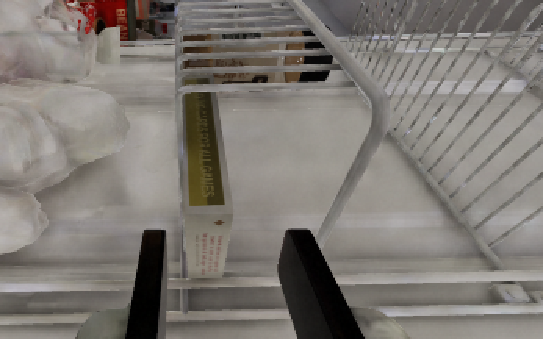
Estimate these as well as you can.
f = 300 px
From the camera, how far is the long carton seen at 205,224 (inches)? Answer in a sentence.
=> The long carton seen at 205,224 has a depth from the camera of 4.1 in.
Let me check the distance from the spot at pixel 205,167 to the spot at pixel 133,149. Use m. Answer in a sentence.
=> Taking depth into account, the spot at pixel 205,167 and the spot at pixel 133,149 are 0.158 m apart.
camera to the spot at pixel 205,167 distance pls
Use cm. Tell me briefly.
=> The spot at pixel 205,167 sits 11.4 cm from the camera.
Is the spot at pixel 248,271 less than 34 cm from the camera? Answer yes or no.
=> yes
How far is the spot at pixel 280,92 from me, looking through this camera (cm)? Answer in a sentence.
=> In camera coordinates, the spot at pixel 280,92 has a depth of 34.9 cm.
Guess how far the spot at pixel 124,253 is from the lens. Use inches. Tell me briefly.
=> The spot at pixel 124,253 sits 6.9 in from the camera.
